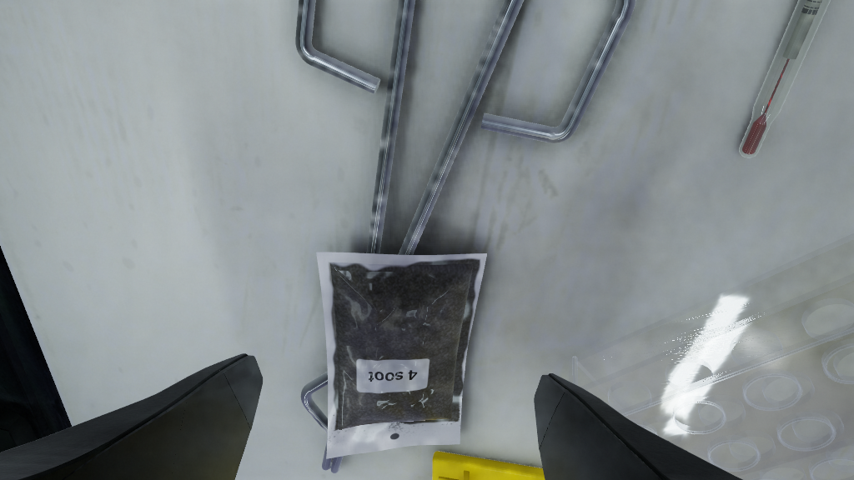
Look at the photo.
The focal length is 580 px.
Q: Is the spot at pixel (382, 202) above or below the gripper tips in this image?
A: Above
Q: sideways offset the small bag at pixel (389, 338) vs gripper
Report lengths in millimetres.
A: left 6
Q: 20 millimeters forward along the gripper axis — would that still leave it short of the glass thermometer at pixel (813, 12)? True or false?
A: True
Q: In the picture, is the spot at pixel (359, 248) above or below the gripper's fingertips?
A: Above
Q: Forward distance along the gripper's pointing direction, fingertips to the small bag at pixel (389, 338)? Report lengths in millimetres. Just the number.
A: 33
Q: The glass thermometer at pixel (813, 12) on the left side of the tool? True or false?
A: False
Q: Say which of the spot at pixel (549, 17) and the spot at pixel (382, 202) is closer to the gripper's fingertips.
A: spot at pixel (382, 202)
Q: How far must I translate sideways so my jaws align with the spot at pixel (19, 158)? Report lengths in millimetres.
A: left 137
